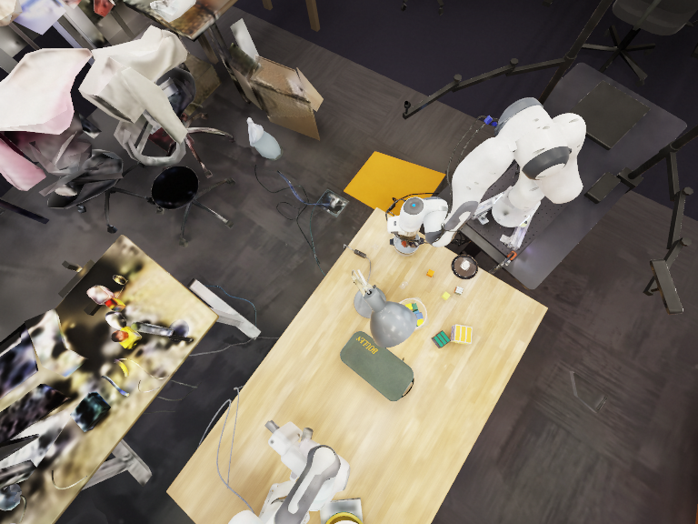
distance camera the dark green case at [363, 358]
The camera sees the dark green case at [363, 358] at a depth of 1.26 m.
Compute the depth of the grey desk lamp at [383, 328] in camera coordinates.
The grey desk lamp at [383, 328] lies at roughly 0.90 m from the camera.
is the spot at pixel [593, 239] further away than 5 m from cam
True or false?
false
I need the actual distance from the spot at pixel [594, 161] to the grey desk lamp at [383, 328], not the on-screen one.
From the spot at pixel [594, 161] to the grey desk lamp at [383, 328] it is 1.41 m.
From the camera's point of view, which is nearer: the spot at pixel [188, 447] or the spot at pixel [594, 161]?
Comparing the spot at pixel [188, 447] and the spot at pixel [594, 161], the smaller distance from the camera belongs to the spot at pixel [594, 161].
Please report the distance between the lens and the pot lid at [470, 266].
The estimated depth of the pot lid at [470, 266] from the camera is 1.40 m.
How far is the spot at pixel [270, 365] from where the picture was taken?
From the viewpoint of this photo, the spot at pixel [270, 365] is 1.36 m away.
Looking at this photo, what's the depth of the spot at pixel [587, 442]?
The camera depth at the spot at pixel [587, 442] is 1.79 m.
